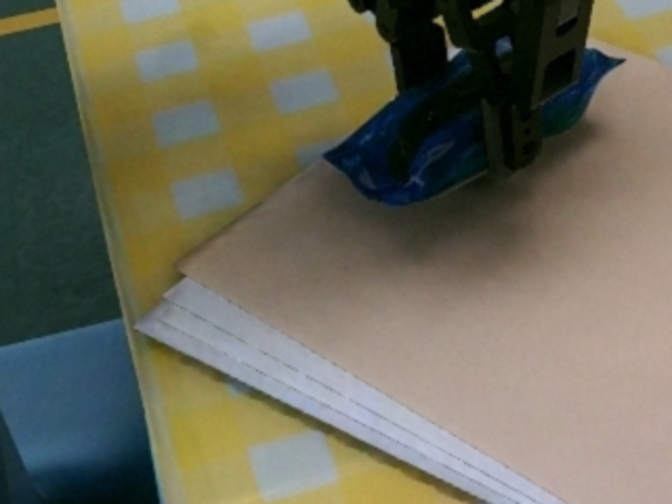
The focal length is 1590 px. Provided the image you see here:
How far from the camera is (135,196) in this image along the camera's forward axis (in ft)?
2.223

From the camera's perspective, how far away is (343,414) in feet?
1.813

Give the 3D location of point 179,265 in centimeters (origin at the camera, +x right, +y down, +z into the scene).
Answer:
(-6.1, 0.5, 62.6)

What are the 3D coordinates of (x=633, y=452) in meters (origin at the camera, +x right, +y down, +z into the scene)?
(0.097, 0.066, 0.516)

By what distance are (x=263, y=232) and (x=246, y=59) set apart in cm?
13.8

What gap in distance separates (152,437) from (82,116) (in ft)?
0.695

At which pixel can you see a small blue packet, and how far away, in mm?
(397,145), 615 mm

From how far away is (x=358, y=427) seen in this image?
548mm

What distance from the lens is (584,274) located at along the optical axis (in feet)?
1.917

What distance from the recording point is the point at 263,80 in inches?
28.67

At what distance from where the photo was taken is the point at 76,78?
29.70 inches

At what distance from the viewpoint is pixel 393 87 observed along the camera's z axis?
70.8 cm

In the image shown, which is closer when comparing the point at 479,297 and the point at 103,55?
the point at 479,297

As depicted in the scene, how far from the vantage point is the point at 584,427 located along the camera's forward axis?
528 mm

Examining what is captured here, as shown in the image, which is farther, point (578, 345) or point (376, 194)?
point (376, 194)

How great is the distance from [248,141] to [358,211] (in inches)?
3.25

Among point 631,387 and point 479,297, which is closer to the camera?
point 631,387
